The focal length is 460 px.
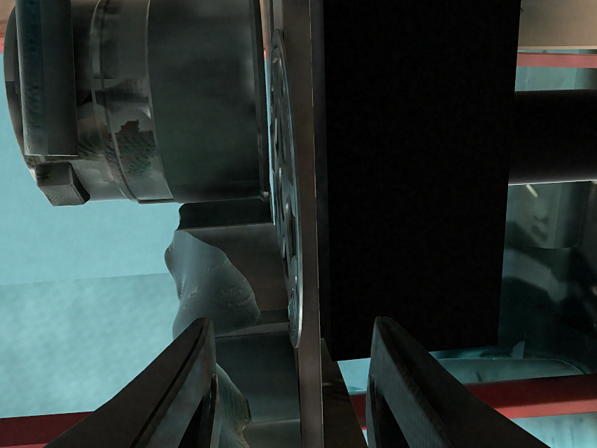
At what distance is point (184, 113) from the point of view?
8.00 inches

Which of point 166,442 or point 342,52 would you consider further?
point 342,52

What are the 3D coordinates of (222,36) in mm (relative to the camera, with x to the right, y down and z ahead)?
(-33, -83, 203)

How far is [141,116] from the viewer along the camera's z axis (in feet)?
0.672

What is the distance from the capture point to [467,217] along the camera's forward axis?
178 mm

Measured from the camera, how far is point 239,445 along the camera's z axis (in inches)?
6.11

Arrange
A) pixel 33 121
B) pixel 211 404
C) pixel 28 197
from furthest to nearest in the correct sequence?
1. pixel 28 197
2. pixel 33 121
3. pixel 211 404

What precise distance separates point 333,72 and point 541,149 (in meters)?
0.134

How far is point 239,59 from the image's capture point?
20.2cm

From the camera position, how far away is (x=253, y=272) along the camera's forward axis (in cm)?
16.8

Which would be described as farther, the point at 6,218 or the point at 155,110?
the point at 6,218

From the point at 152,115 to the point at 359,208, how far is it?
0.332 feet

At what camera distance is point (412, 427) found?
67 millimetres

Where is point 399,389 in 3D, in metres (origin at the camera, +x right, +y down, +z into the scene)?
(0.016, 0.027, 0.074)

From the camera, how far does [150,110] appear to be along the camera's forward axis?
0.204m

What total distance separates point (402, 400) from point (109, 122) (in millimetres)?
182

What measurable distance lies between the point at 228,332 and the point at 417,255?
0.256 ft

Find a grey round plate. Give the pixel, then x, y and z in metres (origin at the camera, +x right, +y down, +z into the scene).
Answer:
(290,177), at (-0.002, -0.011, 0.108)
